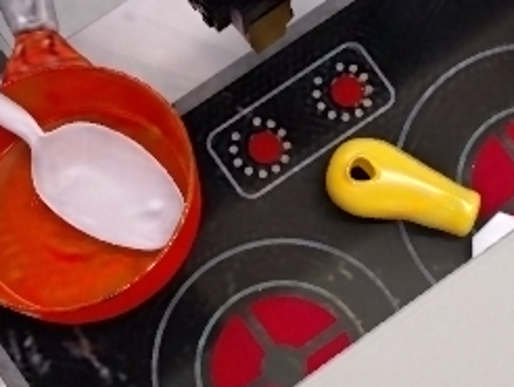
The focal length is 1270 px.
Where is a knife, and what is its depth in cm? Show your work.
Position in the image: (387, 187)
Opposite edges: (328, 169), (480, 200)
Size in the image = √((480 - 328)² + (200 - 169)²) = 155 px
Physical size ≈ 5.5 cm
Depth = focal length · physical size / size in the image = 1270 · 5.5 / 155 = 45.1 cm
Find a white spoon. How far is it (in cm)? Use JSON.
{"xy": [115, 195], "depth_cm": 44.0}
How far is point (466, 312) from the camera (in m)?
0.173
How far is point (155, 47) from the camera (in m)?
0.467
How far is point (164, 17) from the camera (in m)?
0.469
